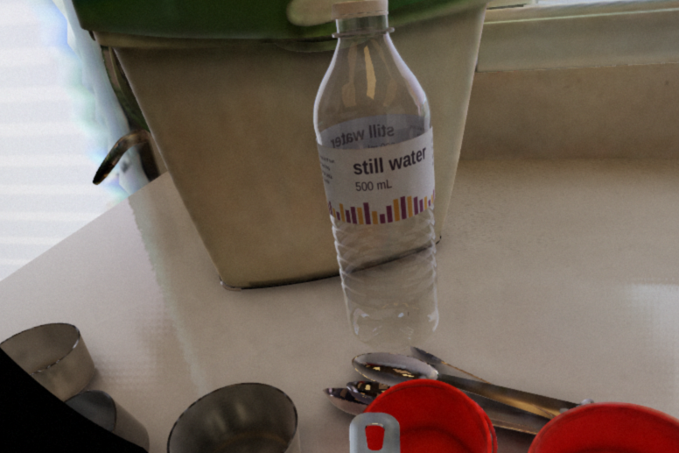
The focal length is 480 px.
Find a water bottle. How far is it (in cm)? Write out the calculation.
Position in the image: (377, 229)
Opposite edges: (323, 186), (434, 182)
Size in the image = √((434 − 323)² + (186 − 182)²) = 111 px
True size ≈ 6.1 cm
Distance = focal length × true size / size in the image = 480 × 6.1 / 111 = 26.4 cm
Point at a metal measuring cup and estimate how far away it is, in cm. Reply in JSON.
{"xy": [211, 451], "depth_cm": 25.6}
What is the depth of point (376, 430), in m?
0.24
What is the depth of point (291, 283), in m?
0.40
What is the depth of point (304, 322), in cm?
35.2
